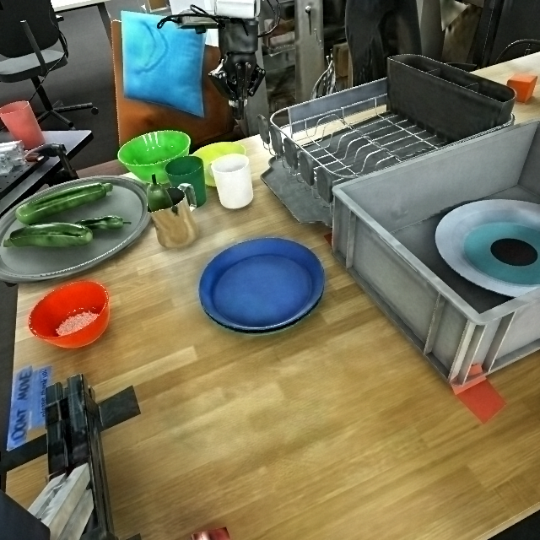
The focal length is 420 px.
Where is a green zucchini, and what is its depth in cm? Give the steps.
Position in the image: (82, 233)
Opposite edges: (47, 222), (48, 246)
Apparent size = √((48 − 47)² + (246 − 222)²) = 24 px
Real size ≈ 4.3 cm
Depth = focal length × real size ÷ apparent size = 420 × 4.3 ÷ 24 = 75.2 cm
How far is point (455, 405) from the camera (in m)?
0.47
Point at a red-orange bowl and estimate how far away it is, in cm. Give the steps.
Position in the image: (58, 310)
Opposite edges: (30, 314), (108, 314)
Apparent size = 108 − 30 = 78 px
Real size ≈ 10.9 cm
Depth = focal length × real size ÷ apparent size = 420 × 10.9 ÷ 78 = 58.7 cm
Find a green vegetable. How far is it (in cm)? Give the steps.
Position in the image: (163, 202)
Opposite edges: (151, 177), (162, 209)
Apparent size = √((162 − 151)² + (209 − 177)²) = 34 px
Real size ≈ 5.4 cm
Depth = focal length × real size ÷ apparent size = 420 × 5.4 ÷ 34 = 66.7 cm
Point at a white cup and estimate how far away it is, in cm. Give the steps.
Position in the image: (235, 189)
Opposite edges: (225, 155), (242, 206)
Apparent size = √((242 − 225)² + (206 − 155)²) = 54 px
Real size ≈ 10.4 cm
Depth = focal length × real size ÷ apparent size = 420 × 10.4 ÷ 54 = 80.9 cm
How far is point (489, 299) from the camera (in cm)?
57.3
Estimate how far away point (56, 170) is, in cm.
104.2
